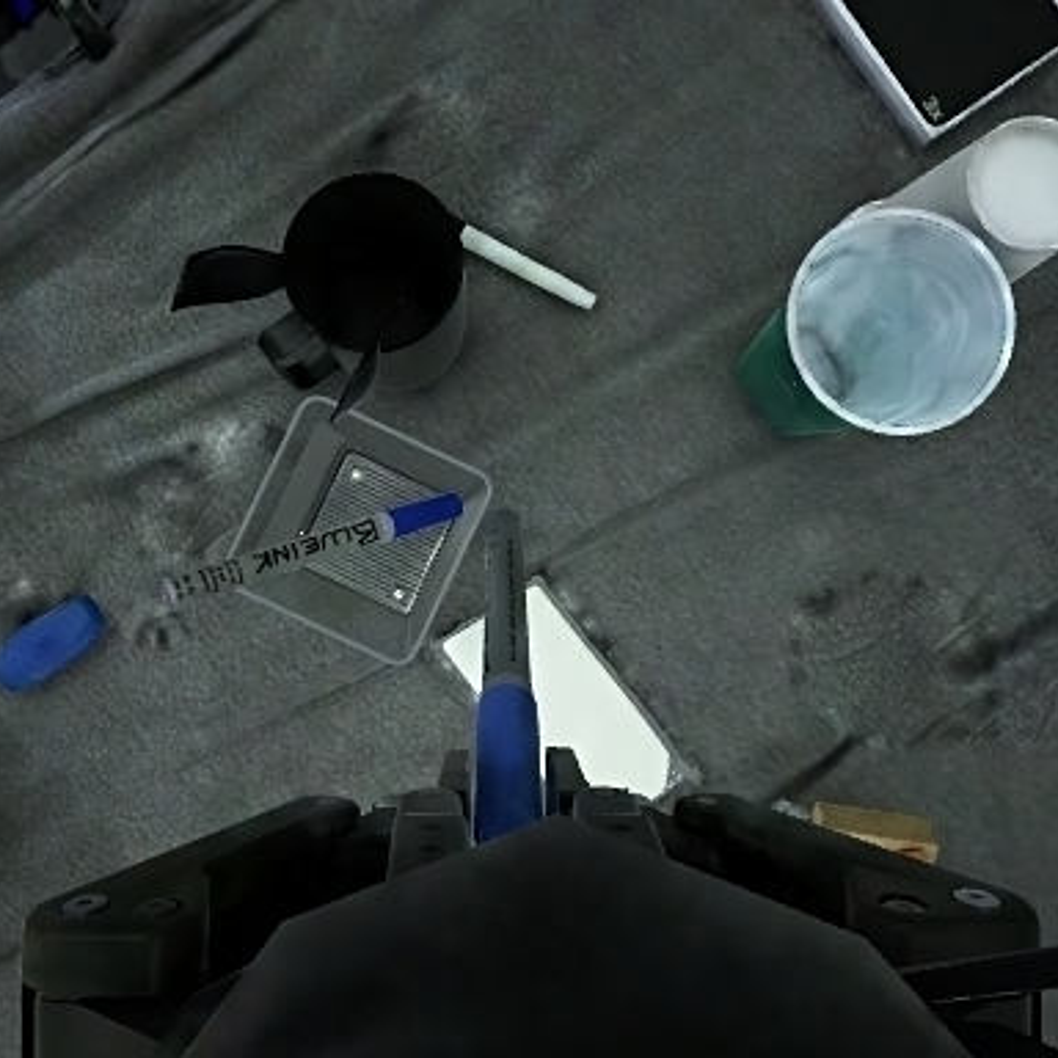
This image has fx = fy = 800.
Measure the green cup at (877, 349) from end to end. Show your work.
Real size ≈ 9.7 cm
Edges: (877, 209), (877, 432)
Size in the image = 432 − 209 = 223 px
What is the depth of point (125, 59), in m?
0.450
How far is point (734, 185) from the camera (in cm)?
46.6
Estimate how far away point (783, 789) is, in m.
0.459
